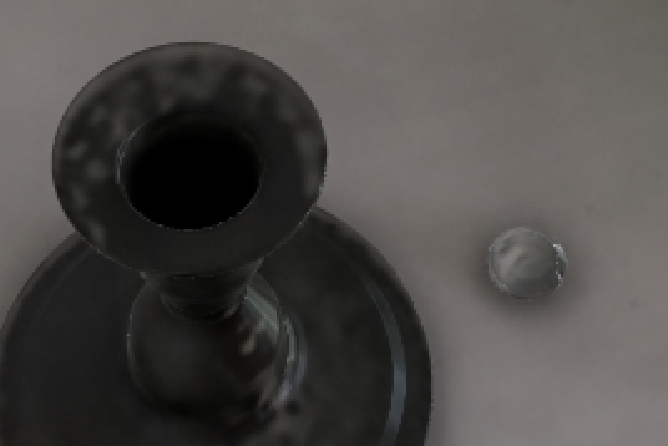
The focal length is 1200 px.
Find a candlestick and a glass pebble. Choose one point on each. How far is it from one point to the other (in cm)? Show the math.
Candlestick: pixel (215, 290), depth ≈ 19.8 cm
Glass pebble: pixel (527, 262), depth ≈ 26.6 cm
Gap in the image plane ≈ 6.7 cm
Depth gap = 26.6 − 19.8 = 6.8 cm
Total distance = √(gap in the image plane² + depth gap²) = √(6.7² + 6.8²) = 9.5 cm
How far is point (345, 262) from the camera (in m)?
0.268
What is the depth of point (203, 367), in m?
0.225
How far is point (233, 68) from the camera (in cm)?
19.2
